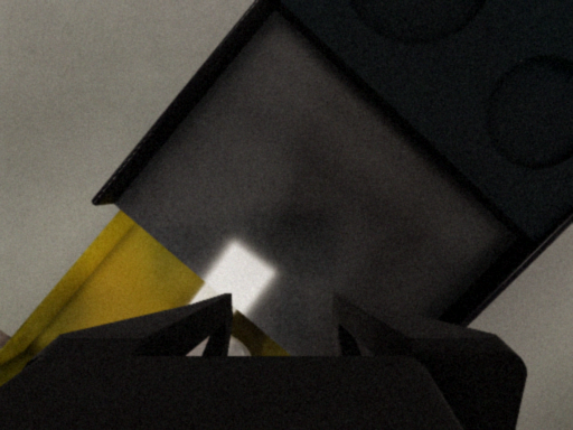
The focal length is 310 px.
> Is pixel x=146, y=78 left or right of the gripper, and by how much in millimeters?
105 millimeters to the left
> Tell me the horizontal and vertical moves to align the end effector with pixel x=143, y=130. (Unit: millimeters)
108 millimeters to the left and 76 millimeters up
> Pixel x=484, y=249: left or right of the hand?
Right
> How far vertically does pixel x=146, y=78 sit from the gripper's forward line, in the gripper's own frame in millimeters?
114 millimeters up
> how far ahead of the gripper tips is pixel x=146, y=78 along its axis
(Unit: millimeters)
133 millimeters
> How far ahead, along the approach direction, is pixel x=484, y=249 from the gripper fingers in millimeters?
53 millimeters
> How far is pixel x=143, y=130 beyond where the jaws currently end, along the gripper axis in millimeters?
128 millimeters
